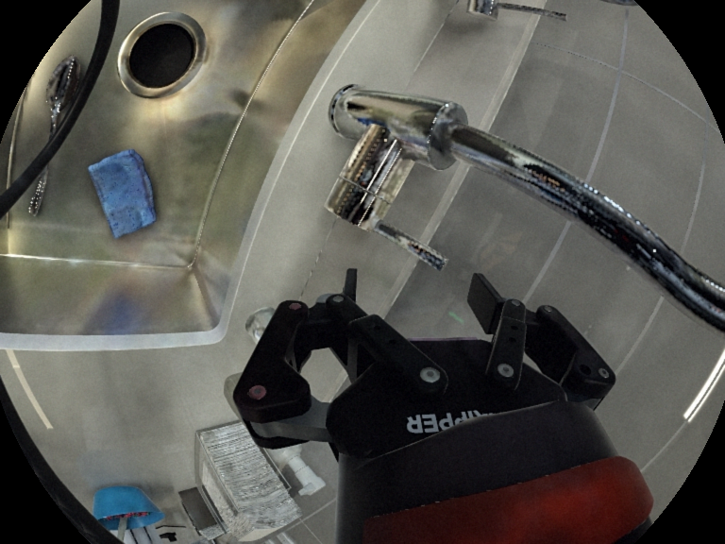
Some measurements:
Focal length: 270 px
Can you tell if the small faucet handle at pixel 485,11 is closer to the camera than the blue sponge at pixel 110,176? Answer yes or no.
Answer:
Yes.
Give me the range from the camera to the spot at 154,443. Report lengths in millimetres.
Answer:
256 mm.
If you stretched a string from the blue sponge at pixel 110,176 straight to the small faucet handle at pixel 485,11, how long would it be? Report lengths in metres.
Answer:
0.434 m.
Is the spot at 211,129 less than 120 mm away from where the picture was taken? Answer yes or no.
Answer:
No.
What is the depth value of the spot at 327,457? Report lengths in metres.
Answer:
0.305 m.
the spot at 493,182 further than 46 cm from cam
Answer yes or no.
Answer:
No.
